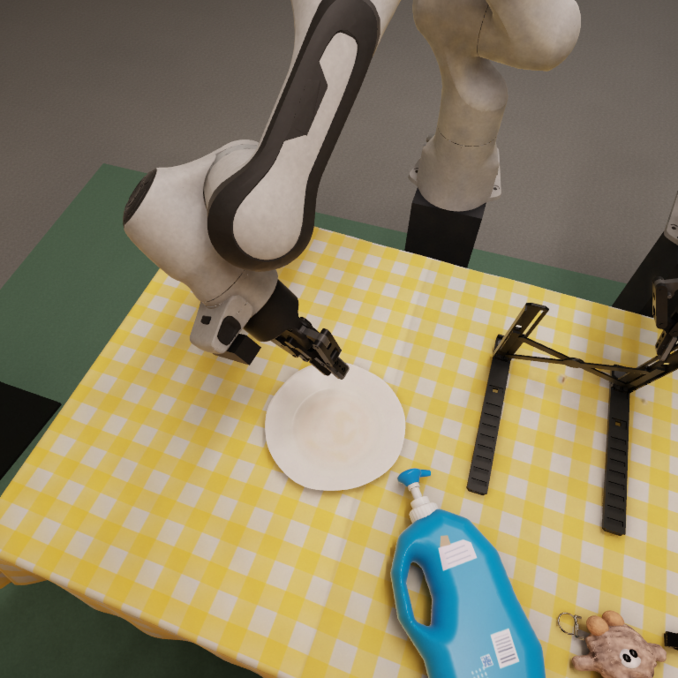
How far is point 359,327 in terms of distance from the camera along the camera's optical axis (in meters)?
0.94

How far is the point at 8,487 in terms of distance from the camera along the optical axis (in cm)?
79.0

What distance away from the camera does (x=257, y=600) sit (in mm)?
713

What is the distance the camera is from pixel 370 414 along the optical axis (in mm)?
852

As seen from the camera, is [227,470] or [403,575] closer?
[403,575]

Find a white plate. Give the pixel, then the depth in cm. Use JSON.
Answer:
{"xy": [339, 419], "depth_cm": 84.7}

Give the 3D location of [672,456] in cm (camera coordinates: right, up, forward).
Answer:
(48.9, -17.3, 82.2)

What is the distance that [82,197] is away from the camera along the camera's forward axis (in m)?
2.13

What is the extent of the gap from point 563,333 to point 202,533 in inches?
25.59

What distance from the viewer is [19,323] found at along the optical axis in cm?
181.2

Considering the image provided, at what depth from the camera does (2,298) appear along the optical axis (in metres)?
1.87

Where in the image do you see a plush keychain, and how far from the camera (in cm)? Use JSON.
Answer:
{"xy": [612, 635], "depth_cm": 65.5}

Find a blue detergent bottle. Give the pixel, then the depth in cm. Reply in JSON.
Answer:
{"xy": [451, 549], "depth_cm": 68.6}

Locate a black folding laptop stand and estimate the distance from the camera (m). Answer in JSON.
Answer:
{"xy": [482, 450], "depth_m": 0.816}

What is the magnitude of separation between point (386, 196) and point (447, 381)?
1400 mm

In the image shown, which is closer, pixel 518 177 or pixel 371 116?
pixel 518 177

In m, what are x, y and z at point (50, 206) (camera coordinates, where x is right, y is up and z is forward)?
(-1.083, 0.499, 2.105)

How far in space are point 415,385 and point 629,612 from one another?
1.337 feet

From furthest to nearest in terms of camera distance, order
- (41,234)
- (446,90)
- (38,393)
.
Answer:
1. (41,234)
2. (38,393)
3. (446,90)

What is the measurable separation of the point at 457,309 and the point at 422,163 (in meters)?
0.32

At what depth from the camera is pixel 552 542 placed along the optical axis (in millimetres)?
754
